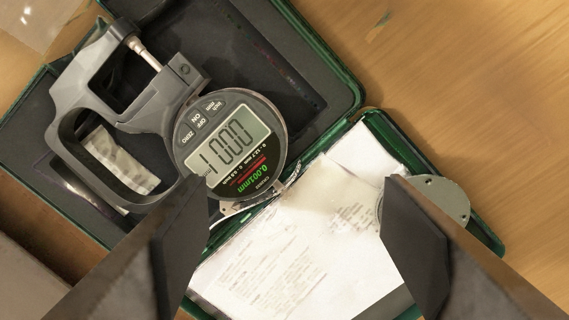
the dark grey digital thickness gauge seen at (250, 146) depth from viewpoint - 6.1 inches
line length pixel (36, 224) to the dark grey digital thickness gauge seen at (250, 146) - 6.6 inches
3D distance between pixel (112, 134) and pixel (310, 253) - 5.5 inches
distance camera to pixel (367, 4) - 7.0 inches
farther target (pixel (534, 261), pixel (220, 126)) - Pixel (534, 261)
depth at pixel (348, 238) - 8.1 inches
